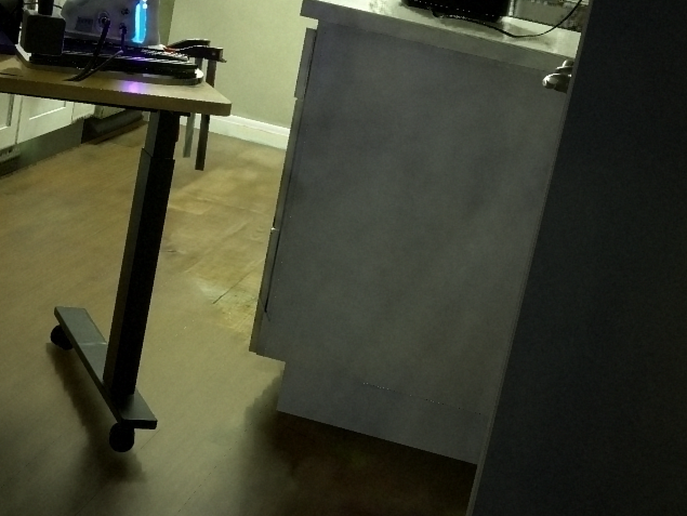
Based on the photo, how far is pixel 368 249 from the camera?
10.911 ft

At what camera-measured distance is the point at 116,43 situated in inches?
118.49

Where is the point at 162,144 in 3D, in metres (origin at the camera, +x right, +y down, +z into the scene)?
(-0.351, -0.221, 3.011)

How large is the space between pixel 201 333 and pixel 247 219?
3.796ft

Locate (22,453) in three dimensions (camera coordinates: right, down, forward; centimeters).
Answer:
(-62.3, 38.0, 300.0)

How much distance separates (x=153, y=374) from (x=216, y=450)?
15.68 inches

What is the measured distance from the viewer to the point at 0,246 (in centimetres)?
421.0

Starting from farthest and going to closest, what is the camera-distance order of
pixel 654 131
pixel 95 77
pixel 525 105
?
1. pixel 525 105
2. pixel 95 77
3. pixel 654 131

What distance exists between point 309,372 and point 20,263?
1.06 meters

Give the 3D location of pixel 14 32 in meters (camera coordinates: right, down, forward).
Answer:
(-0.617, -0.422, 2.905)

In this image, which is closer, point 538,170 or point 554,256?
point 554,256

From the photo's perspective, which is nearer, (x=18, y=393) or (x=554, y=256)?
(x=554, y=256)

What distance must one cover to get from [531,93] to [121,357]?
0.99 m

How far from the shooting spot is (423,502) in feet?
10.30

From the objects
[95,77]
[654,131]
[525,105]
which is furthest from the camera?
[525,105]

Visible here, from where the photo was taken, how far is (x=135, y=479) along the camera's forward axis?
298.6 cm

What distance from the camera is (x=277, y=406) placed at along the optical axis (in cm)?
345.9

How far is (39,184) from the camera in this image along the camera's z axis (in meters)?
4.88

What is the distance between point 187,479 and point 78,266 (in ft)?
4.19

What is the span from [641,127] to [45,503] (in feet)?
4.83

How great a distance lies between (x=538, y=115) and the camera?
10.419ft

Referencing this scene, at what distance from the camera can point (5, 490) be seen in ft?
9.31

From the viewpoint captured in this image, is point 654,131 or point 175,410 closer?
point 654,131
